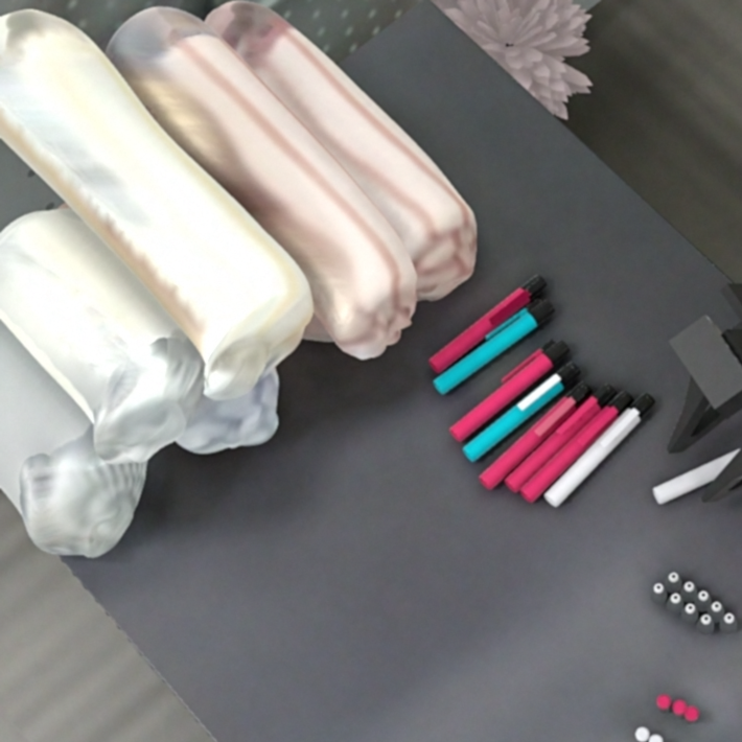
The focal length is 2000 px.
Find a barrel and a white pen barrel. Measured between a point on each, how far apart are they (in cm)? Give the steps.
Barrel: pixel (552, 493), depth ~ 110.1 cm
White pen barrel: pixel (668, 487), depth ~ 109.9 cm
Gap in the image plane ~ 6.4 cm
Depth gap = 110.1 - 109.9 = 0.2 cm
Distance = sqrt(gap in the image plane**2 + depth gap**2) = sqrt(6.4**2 + 0.2**2) = 6.4 cm
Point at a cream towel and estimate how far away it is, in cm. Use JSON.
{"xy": [208, 300], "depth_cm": 101.4}
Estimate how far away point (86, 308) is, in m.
1.039
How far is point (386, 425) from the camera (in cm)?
113.4
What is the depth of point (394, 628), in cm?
108.4
